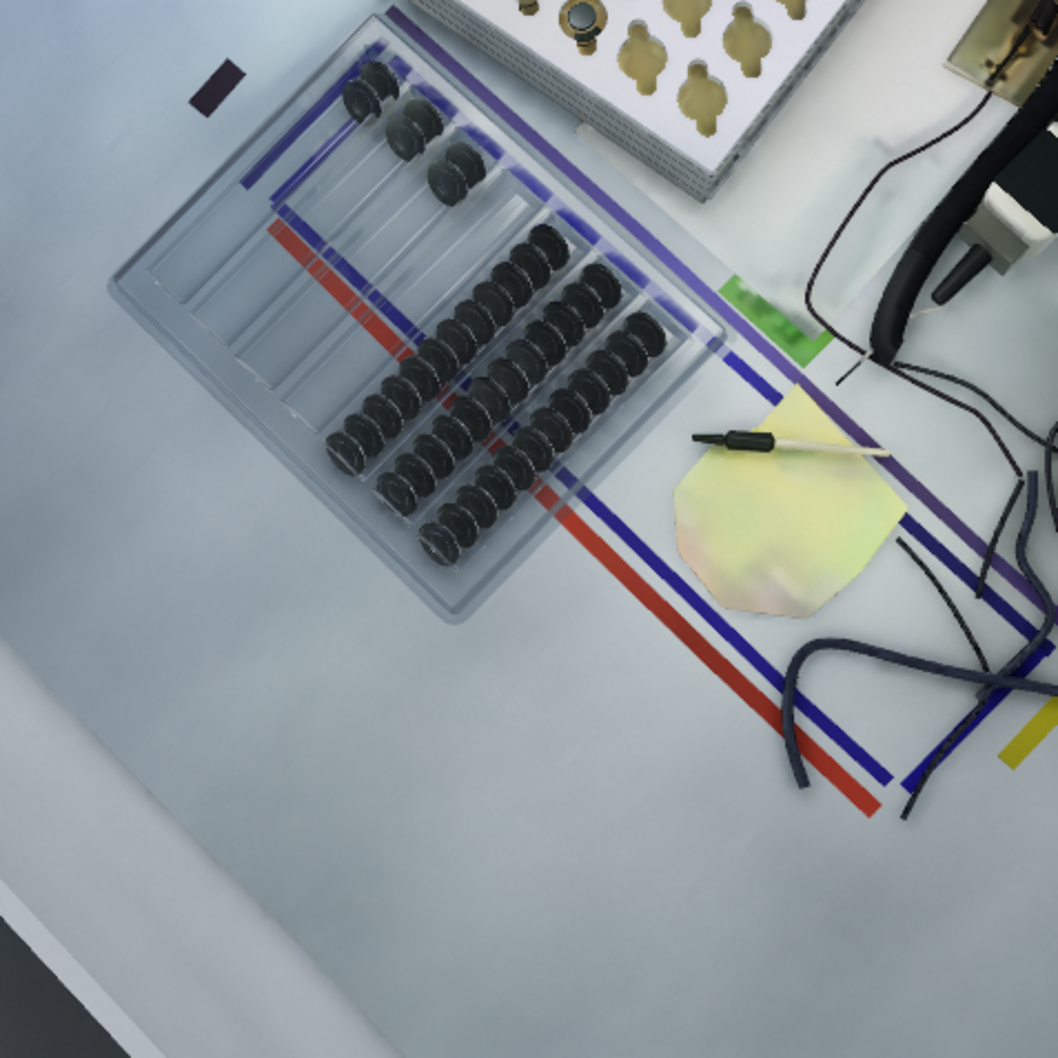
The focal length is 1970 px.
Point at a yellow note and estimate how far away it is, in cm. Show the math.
Location: (797, 517)
Opposite edges: (676, 525), (884, 540)
Span in the image = sqrt((884 - 676)**2 + (540 - 525)**2) = 209 px
Physical span ~ 13.0 cm
Depth = focal length * physical span / span in the image = 1970 * 13.0 / 209 = 122.5 cm
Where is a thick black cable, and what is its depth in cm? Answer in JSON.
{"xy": [977, 174], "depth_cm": 125.3}
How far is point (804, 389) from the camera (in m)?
1.264
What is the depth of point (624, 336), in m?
1.251
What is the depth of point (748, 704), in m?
1.239
